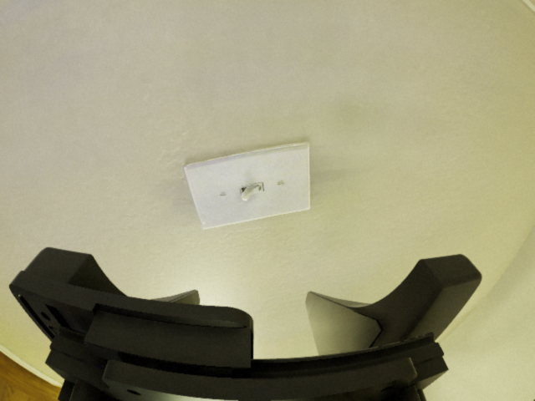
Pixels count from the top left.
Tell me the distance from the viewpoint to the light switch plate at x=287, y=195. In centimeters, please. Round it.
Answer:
The depth is 26 cm.
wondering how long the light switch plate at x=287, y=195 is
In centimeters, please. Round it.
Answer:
About 12 cm.
